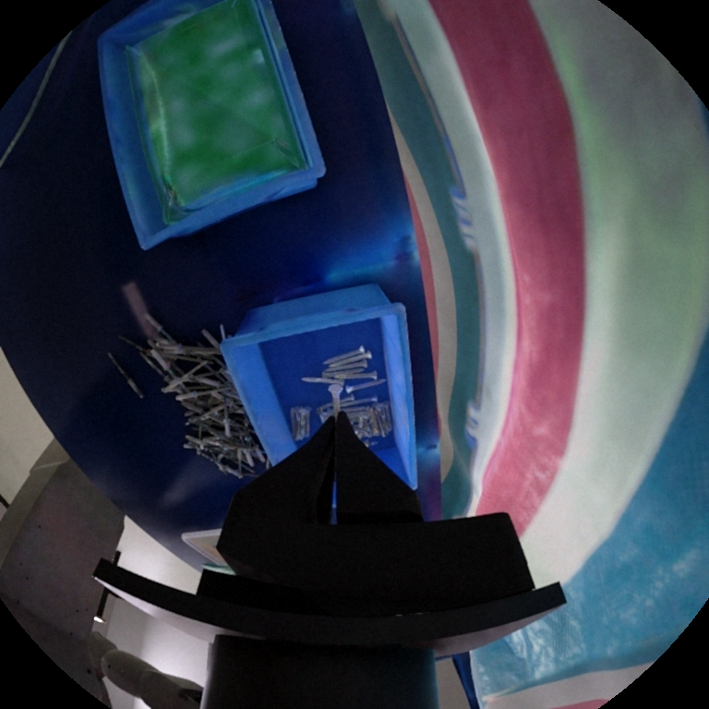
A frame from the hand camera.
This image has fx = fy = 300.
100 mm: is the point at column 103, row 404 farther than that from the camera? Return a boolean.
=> true
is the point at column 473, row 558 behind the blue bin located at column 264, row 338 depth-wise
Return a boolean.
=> false
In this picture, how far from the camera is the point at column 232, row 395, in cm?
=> 20.1 cm
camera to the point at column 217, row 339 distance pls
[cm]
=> 18.8 cm
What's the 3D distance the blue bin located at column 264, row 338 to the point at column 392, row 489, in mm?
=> 99 mm
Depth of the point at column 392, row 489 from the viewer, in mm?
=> 65 mm
